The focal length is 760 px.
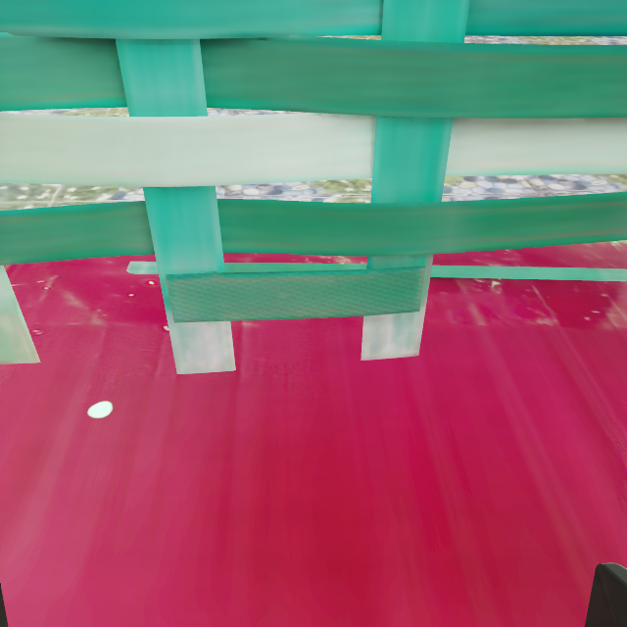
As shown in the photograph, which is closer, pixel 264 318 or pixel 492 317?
pixel 264 318

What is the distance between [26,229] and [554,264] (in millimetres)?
363

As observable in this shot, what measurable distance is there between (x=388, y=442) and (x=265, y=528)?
2.71 inches

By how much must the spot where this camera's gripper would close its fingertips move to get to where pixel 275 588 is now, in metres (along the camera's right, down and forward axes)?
(-0.010, 0.049, 0.140)

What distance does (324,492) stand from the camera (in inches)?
11.40

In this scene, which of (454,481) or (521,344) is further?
(521,344)

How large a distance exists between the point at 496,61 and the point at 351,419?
0.675 ft

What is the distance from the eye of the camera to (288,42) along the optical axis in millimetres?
145

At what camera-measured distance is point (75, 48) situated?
0.145m

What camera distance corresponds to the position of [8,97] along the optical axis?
150 mm

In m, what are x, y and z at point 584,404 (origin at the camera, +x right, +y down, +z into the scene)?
(0.122, 0.041, 0.341)

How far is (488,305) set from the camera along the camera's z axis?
0.418m

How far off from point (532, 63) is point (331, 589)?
0.178 meters

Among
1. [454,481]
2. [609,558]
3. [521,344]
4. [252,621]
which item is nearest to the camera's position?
[252,621]

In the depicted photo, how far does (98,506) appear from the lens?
0.922 ft

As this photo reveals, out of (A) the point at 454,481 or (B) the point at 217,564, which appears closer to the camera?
(B) the point at 217,564

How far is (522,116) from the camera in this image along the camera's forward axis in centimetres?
15.5

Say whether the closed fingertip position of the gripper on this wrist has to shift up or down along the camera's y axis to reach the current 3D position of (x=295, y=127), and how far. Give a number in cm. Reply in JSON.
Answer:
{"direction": "up", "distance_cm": 8.0}

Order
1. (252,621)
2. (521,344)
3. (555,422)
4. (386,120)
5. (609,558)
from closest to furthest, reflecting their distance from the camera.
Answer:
(386,120)
(252,621)
(609,558)
(555,422)
(521,344)

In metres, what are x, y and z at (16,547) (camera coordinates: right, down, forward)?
(-0.104, 0.082, 0.264)

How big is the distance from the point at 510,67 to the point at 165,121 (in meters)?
0.069

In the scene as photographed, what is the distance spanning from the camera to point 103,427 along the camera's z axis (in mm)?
321

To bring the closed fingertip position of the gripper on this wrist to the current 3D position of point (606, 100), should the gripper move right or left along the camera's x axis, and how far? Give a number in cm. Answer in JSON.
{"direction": "right", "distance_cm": 6.2}

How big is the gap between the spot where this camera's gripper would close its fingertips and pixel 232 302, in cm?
8.9

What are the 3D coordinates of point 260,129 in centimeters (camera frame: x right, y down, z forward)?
(-1.1, -3.8, 15.6)

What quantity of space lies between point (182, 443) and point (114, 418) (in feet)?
0.116

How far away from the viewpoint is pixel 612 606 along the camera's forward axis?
103 mm
